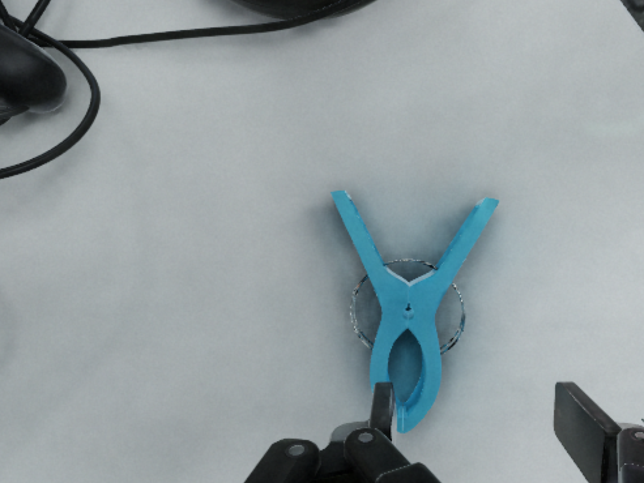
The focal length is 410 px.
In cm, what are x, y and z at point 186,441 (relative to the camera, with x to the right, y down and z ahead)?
(-7.3, 11.2, 23.7)

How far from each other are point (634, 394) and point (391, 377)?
0.423 ft

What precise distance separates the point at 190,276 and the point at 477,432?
0.178 metres

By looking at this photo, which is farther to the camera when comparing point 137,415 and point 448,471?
point 137,415

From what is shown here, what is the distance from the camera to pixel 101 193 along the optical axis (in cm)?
24.8

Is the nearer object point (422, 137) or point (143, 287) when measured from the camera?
point (422, 137)

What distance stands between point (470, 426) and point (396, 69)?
194mm

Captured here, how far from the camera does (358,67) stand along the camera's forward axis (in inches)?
8.69

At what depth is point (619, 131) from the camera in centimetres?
19.3

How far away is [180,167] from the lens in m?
0.239

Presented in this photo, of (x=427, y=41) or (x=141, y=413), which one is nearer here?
(x=427, y=41)

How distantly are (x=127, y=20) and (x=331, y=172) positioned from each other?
136mm

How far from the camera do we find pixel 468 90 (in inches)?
8.22

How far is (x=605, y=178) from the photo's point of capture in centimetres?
19.4

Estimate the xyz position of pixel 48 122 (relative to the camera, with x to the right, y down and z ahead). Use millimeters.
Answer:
(-144, -63, 255)

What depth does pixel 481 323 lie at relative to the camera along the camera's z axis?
0.673 ft

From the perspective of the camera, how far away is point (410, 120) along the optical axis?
8.45 inches
